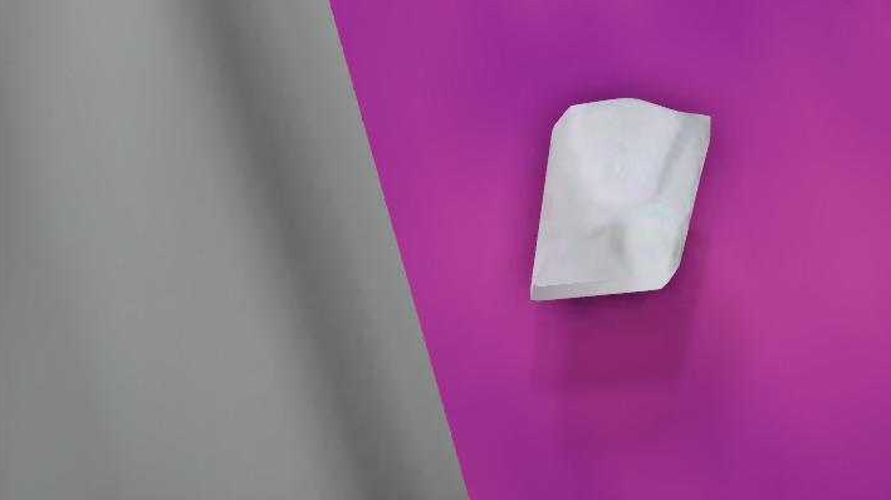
The physical width of the folded white paper comes out to 3.3 cm.
